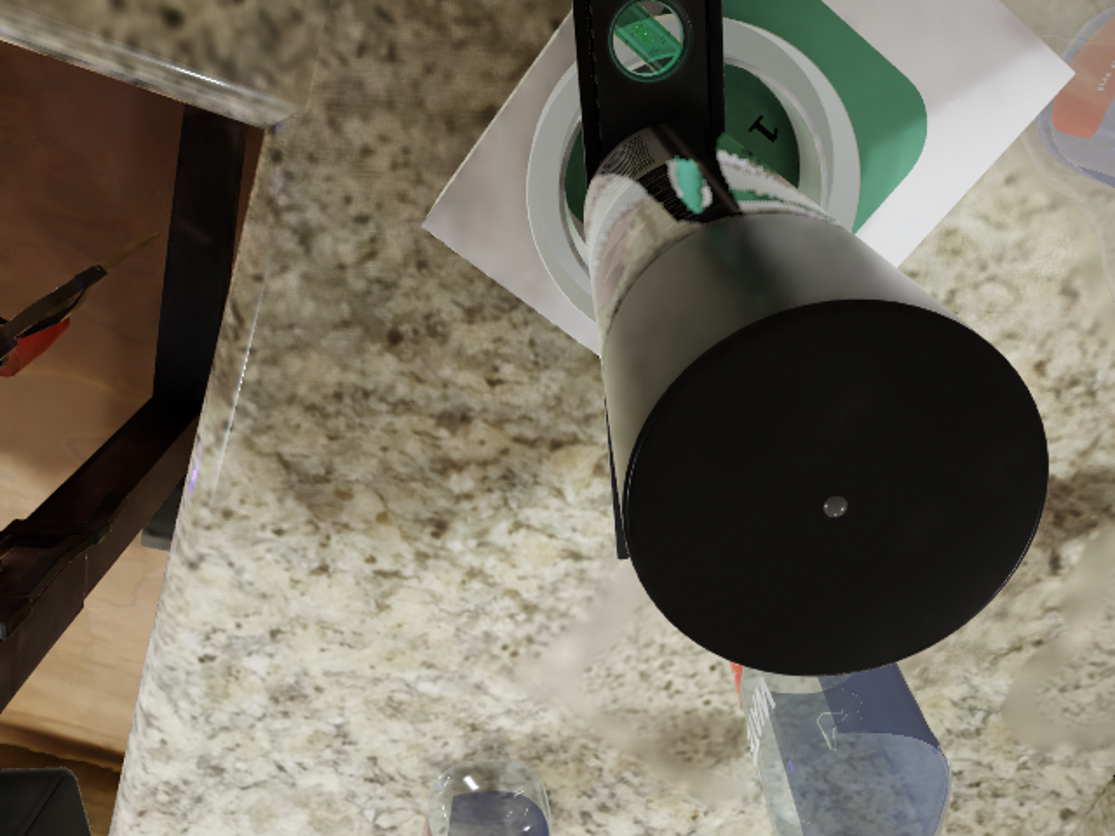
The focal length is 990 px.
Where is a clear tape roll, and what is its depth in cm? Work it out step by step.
Pixel: (814, 108)
Edge pixels: (749, 24), (856, 207)
Size in the image = sqrt((856 - 749)^2 + (207 - 24)^2) = 212 px
Real size: about 6.1 cm
Depth = focal length * real size / size in the image = 990 * 6.1 / 212 = 28.5 cm
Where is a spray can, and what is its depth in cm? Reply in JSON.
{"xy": [640, 215], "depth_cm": 18.5}
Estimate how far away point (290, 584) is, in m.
0.459
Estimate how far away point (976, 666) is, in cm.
47.6
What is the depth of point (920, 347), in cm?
11.1
